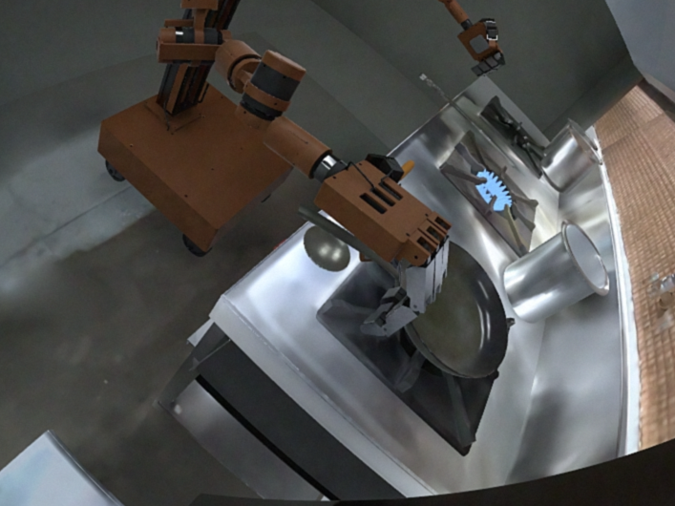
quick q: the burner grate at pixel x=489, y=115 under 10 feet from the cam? yes
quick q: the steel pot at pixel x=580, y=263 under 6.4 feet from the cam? yes
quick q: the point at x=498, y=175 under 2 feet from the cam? no
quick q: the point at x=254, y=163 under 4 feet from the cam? no
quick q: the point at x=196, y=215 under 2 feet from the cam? no
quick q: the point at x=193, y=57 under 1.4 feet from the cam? no
